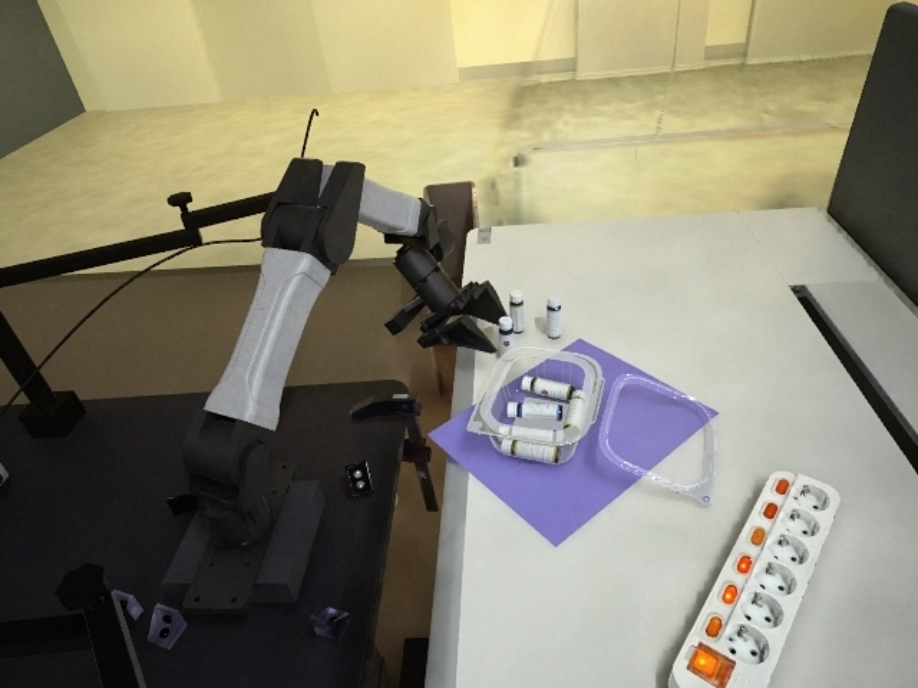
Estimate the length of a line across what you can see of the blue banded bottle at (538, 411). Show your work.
True size ≈ 7.7 cm
Edges: (508, 409), (562, 413)
Size in pixels = sqrt((562 - 508)^2 + (413 - 409)^2) = 54 px
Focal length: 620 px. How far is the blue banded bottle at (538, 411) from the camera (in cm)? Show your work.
Depth = focal length * true size / size in pixels = 620 * 7.7 / 54 = 88.4 cm
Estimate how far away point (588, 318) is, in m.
1.103
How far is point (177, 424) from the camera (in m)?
0.968
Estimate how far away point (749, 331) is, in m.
1.030
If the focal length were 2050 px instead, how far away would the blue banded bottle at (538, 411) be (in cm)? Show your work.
Depth = focal length * true size / size in pixels = 2050 * 7.7 / 54 = 292.3 cm
